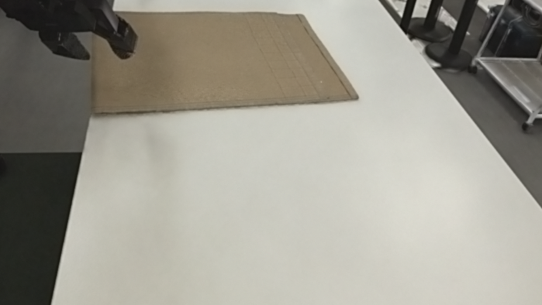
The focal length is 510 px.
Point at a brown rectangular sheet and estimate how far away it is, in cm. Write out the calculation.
Location: (215, 64)
Opposite edges: (90, 63), (336, 63)
Apparent span = 336 - 90 = 246 px
Actual span ≈ 41.9 cm
Depth = focal length × actual span / apparent span = 510 × 41.9 / 246 = 86.9 cm
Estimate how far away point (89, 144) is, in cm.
67.1
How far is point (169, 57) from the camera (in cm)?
87.0
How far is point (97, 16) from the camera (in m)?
0.617
